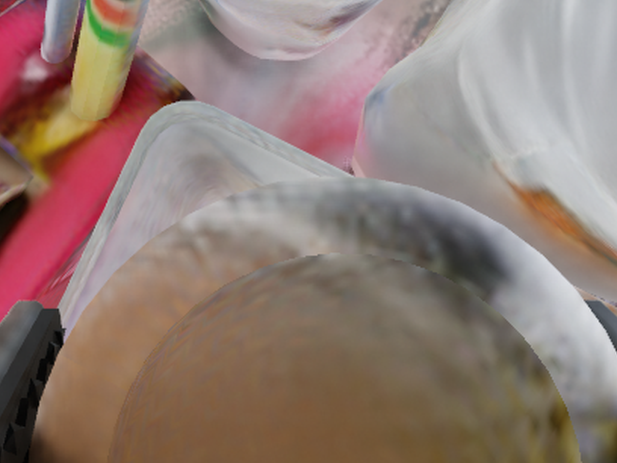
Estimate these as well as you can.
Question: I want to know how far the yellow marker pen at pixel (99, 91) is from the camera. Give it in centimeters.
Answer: 20.2 centimeters.

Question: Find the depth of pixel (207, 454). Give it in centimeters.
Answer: 7.1 centimeters.

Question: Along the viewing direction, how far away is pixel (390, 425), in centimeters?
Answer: 7.2 centimeters.

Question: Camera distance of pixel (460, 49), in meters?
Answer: 0.225 meters.

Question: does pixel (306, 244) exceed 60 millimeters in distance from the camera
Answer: Yes.

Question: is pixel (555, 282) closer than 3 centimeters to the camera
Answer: No.

